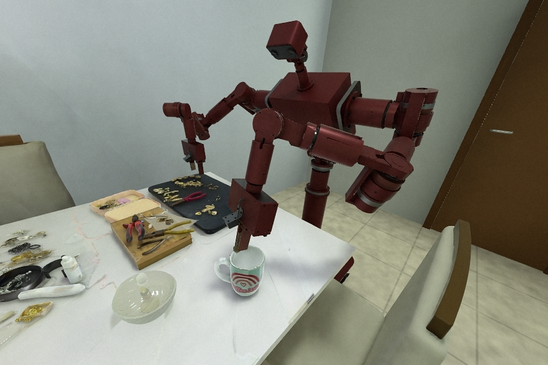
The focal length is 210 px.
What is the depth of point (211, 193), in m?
0.94
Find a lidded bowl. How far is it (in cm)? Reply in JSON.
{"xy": [147, 291], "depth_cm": 42.2}
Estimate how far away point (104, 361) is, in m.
0.38
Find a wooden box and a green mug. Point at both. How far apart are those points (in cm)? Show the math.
Wooden box: pixel (159, 252), depth ≈ 59.7 cm
Green mug: pixel (252, 265), depth ≈ 56.0 cm
Gap in the image plane ≈ 27.5 cm
Depth gap = 59.7 - 56.0 = 3.7 cm
Distance = √(gap in the image plane² + depth gap²) = √(27.5² + 3.7²) = 27.7 cm
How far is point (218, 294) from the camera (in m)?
0.52
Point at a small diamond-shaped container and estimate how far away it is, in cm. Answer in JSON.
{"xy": [31, 313], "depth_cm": 44.3}
